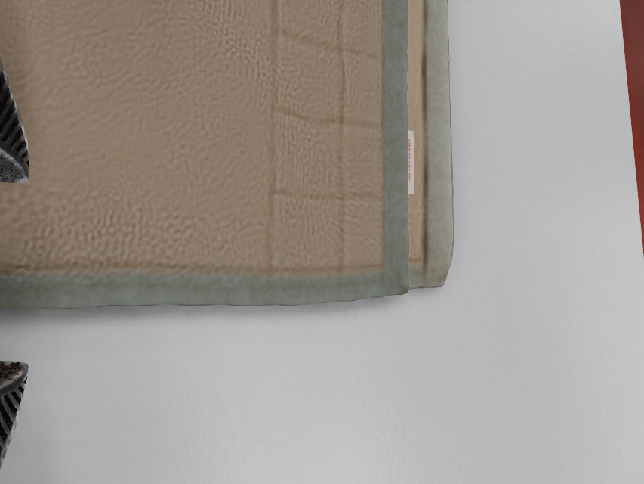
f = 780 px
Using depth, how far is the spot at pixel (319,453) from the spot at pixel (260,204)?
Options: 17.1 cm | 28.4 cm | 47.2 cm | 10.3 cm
10.3 cm
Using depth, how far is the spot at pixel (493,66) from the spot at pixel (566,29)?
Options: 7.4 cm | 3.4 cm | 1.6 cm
7.4 cm
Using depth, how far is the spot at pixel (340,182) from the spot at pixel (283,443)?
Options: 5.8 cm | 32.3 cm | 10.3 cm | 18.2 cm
10.3 cm
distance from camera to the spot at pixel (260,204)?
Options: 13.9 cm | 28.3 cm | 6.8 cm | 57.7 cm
28.3 cm
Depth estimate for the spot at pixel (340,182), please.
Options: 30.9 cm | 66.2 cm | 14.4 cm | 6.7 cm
30.9 cm
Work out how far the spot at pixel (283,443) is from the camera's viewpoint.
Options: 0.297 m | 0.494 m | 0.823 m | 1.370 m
0.297 m
